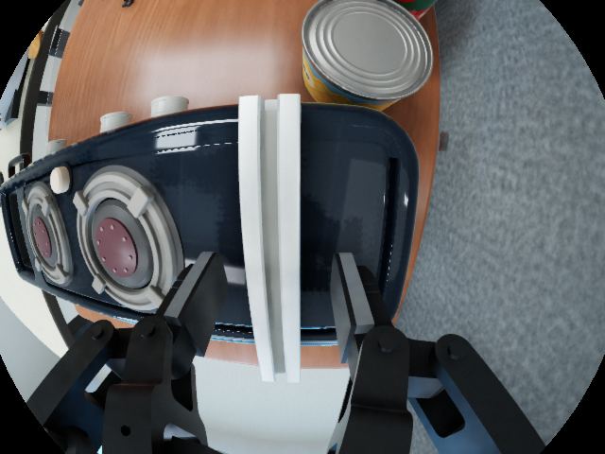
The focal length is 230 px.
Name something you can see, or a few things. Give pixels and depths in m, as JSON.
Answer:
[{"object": "grooved bar", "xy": [278, 281], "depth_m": 0.088}]

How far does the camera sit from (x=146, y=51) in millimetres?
120

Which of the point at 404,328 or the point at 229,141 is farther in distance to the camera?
the point at 404,328

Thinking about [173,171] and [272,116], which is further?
[173,171]

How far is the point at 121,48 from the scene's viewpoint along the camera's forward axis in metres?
0.12

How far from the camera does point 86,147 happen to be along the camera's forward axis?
0.286 ft

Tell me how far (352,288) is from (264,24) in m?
0.18

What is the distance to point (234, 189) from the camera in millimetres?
96

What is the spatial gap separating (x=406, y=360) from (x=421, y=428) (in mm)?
147

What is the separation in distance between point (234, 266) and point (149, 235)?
1.86 inches

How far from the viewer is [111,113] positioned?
0.10 meters

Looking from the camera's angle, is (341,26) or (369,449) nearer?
(369,449)

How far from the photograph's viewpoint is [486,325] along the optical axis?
0.08 m

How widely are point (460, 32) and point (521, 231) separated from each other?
14.7 cm

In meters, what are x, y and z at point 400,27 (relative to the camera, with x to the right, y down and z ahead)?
(0.052, -0.105, 0.078)

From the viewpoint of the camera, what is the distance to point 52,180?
0.261ft

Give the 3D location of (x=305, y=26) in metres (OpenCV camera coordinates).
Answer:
(0.002, -0.096, 0.078)

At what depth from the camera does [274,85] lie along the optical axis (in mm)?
135
